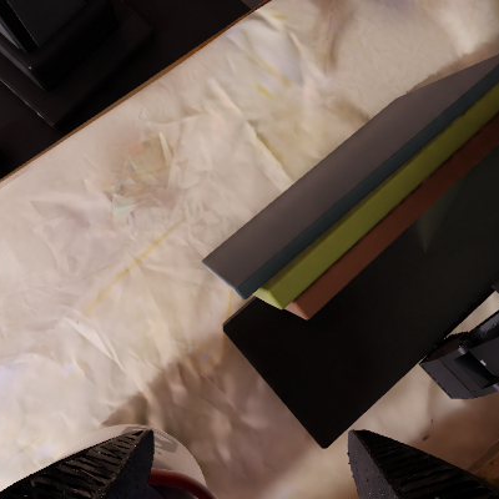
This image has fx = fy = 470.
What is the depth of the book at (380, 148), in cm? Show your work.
Physical size ≈ 20.5 cm
Opposite edges: (222, 281), (490, 57)
Size in the image = √((490 − 222)² + (281 − 57)²) = 349 px
Distance = focal length × physical size ÷ size in the image = 470 × 20.5 ÷ 349 = 27.6 cm
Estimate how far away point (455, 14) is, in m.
0.390
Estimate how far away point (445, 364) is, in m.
0.249
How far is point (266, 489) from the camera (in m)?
0.341
